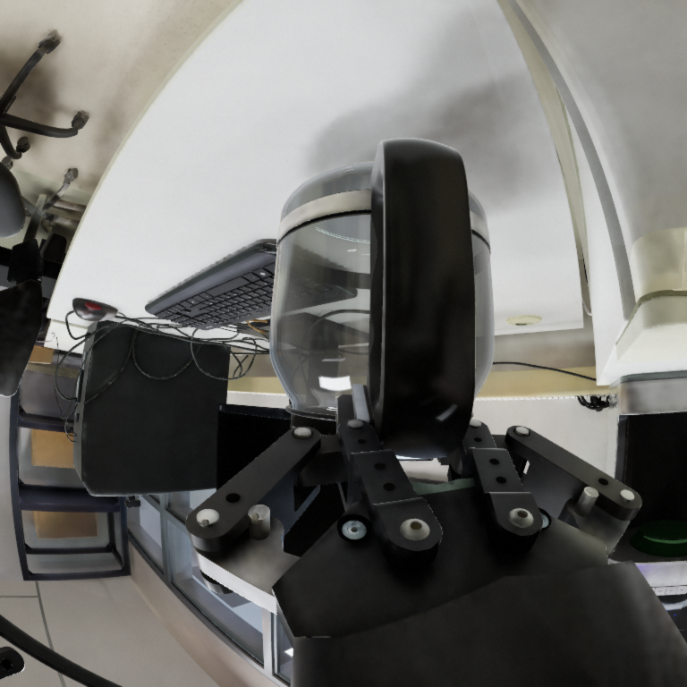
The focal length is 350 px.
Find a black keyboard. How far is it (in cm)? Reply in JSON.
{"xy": [249, 292], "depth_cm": 47.9}
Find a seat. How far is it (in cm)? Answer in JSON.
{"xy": [69, 176], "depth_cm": 103.6}
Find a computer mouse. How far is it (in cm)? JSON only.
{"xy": [89, 314], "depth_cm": 61.6}
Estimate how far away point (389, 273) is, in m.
0.11
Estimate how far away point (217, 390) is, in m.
1.08
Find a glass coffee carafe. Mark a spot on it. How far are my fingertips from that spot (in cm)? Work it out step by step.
Where the fingertips would meet: at (396, 403), depth ≈ 16.7 cm
Glass coffee carafe: at (393, 220), depth ≈ 11.1 cm
Forward = object depth − fingertip depth = 11.1 − 16.7 = -5.6 cm
Right of the fingertips ≈ -0.9 cm
Down from the fingertips ≈ -7.0 cm
Distance = √(forward² + right² + down²) = √((-5.6)² + (-0.9)² + (-7.0)²) = 9.0 cm
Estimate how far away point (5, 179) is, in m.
0.50
